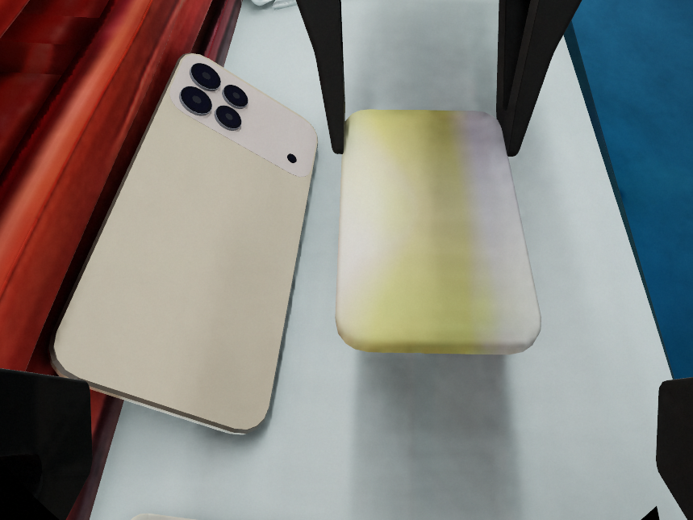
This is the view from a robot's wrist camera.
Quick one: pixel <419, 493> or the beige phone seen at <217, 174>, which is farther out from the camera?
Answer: beige phone seen at <217, 174>
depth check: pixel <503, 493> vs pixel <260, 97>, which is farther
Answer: pixel <260, 97>
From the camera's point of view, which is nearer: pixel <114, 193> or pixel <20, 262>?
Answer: pixel <20, 262>
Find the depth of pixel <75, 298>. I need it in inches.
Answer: 7.4
